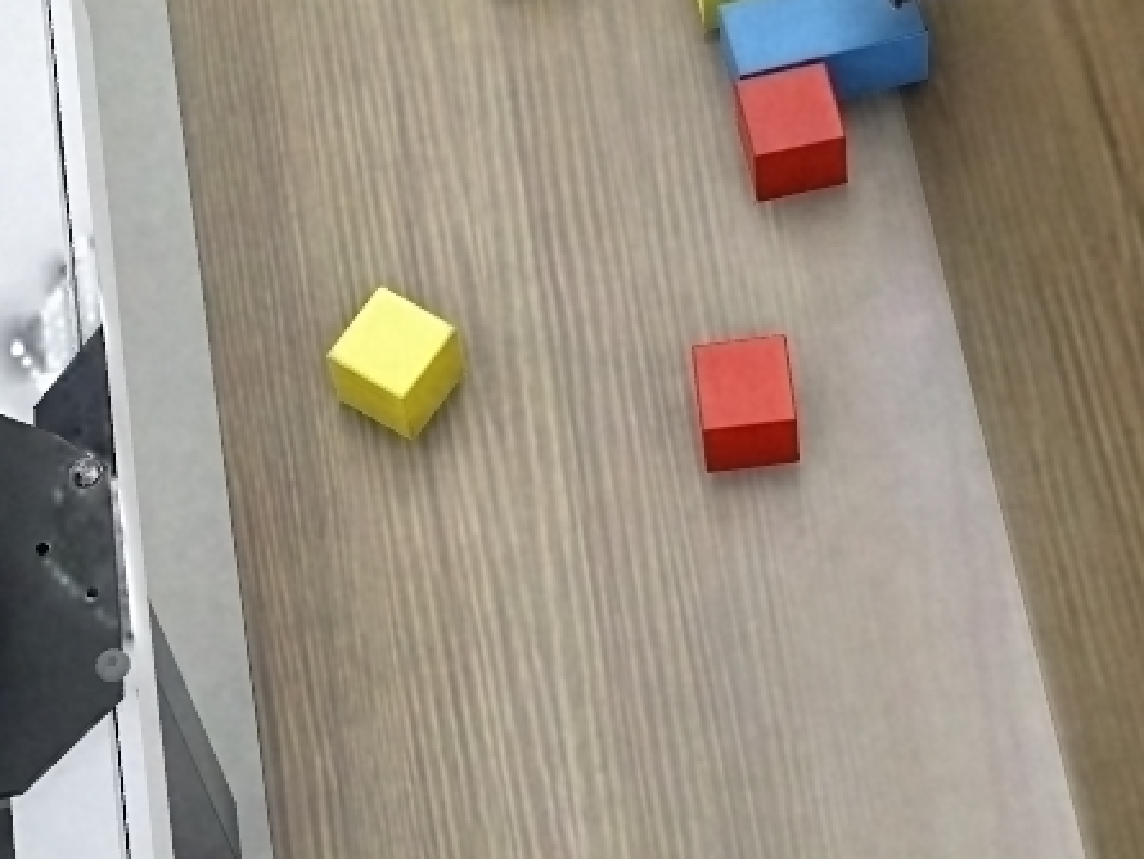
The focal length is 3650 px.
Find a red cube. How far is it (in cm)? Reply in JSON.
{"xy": [798, 99], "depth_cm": 113.3}
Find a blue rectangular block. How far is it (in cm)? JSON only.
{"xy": [875, 55], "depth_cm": 114.7}
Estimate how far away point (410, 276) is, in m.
1.141
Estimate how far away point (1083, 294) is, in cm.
112.6
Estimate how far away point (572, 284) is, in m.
1.137
